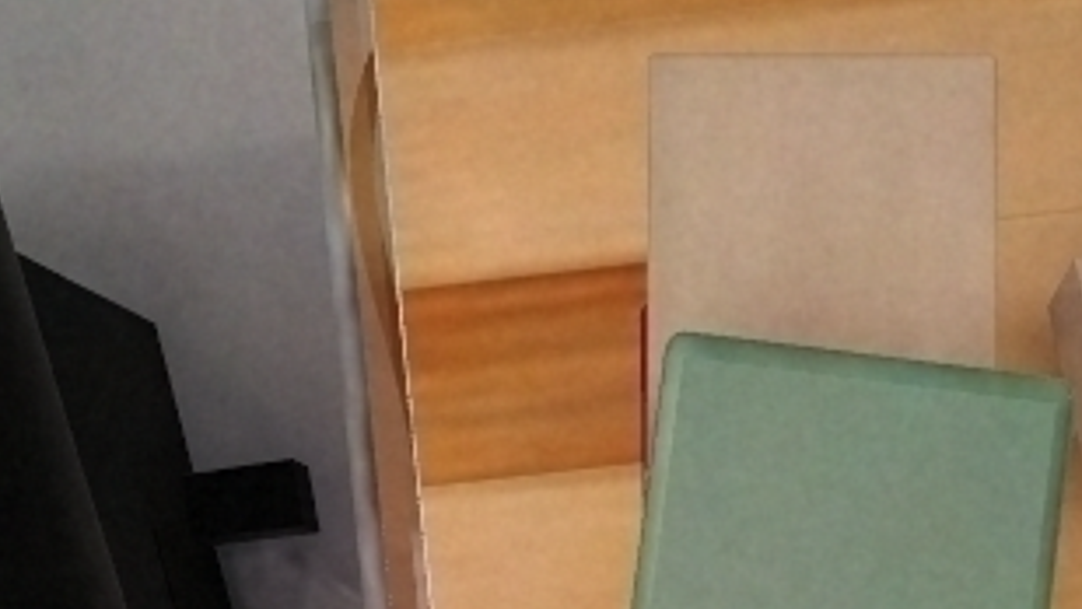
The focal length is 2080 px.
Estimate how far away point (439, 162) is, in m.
0.281
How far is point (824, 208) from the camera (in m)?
0.173
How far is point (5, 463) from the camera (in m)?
0.520
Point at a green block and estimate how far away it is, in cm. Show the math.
Position in the image: (782, 491)
Opposite edges: (640, 536), (1053, 588)
Size in the image = √((1053 − 640)² + (588 − 536)²) = 416 px
Actual size ≈ 2.9 cm
Distance = focal length × actual size ÷ size in the image = 2080 × 2.9 ÷ 416 = 14.5 cm
